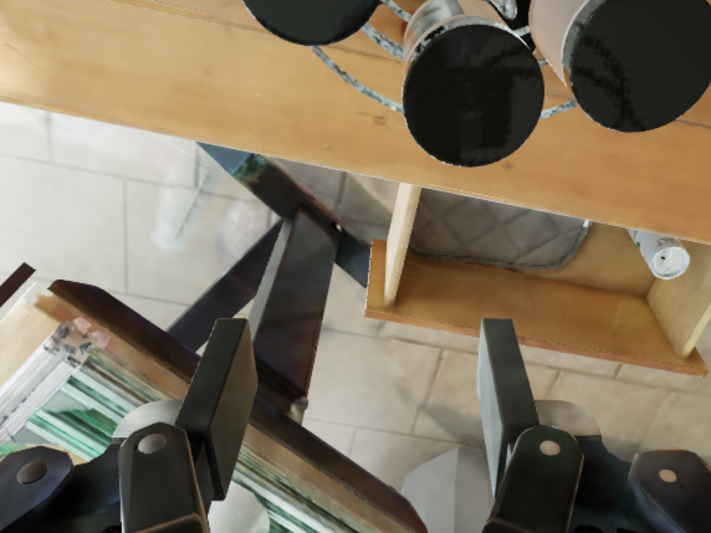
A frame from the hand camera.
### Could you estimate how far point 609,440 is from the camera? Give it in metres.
1.733 metres from the camera.

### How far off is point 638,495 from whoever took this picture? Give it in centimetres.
About 10.2 centimetres from the camera.

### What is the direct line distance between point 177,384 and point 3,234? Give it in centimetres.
I'd say 104.5 centimetres.

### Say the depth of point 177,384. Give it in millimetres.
Roughly 716 millimetres.

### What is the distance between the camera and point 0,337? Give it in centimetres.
Close to 67.4 centimetres.

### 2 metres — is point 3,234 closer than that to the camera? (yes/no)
yes

